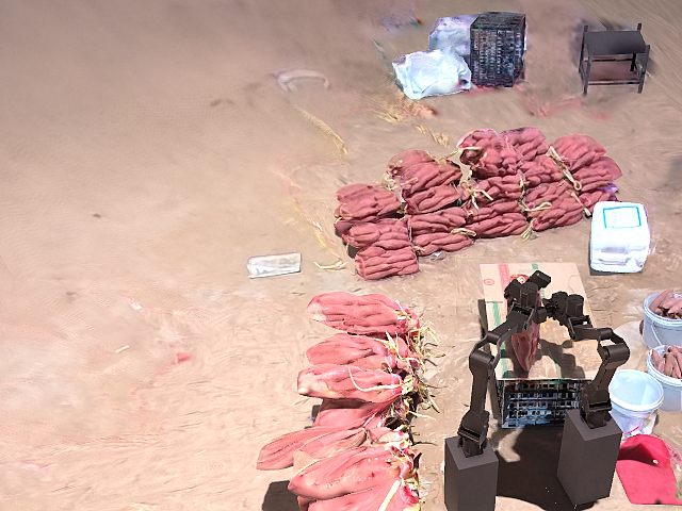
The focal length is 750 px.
Ignore everything else; how wide is the white boxy container at (612, 237)? In metres, please. Digits only.
0.30
What's the z-distance of the white boxy container at (612, 237) from the camera? In metres, please. Digits only.
3.75
